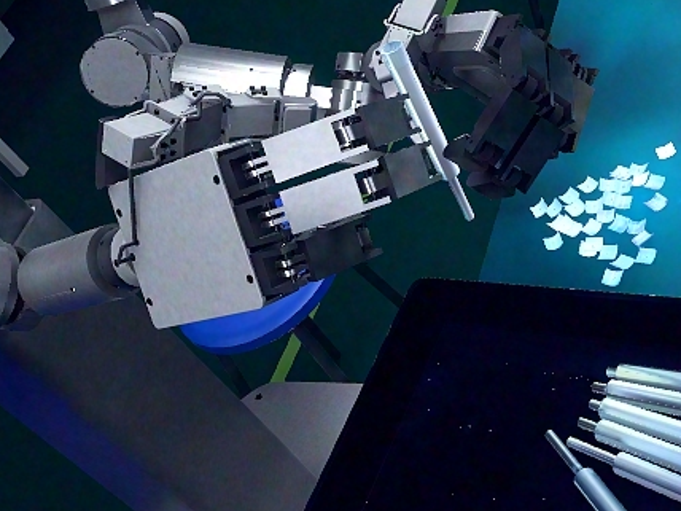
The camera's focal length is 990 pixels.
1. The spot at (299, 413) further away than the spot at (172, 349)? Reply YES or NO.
YES
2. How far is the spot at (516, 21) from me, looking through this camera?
It's roughly 27.6 in from the lens.
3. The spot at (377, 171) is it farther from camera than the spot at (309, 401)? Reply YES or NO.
NO
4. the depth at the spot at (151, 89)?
The spot at (151, 89) sits about 38.6 in away.
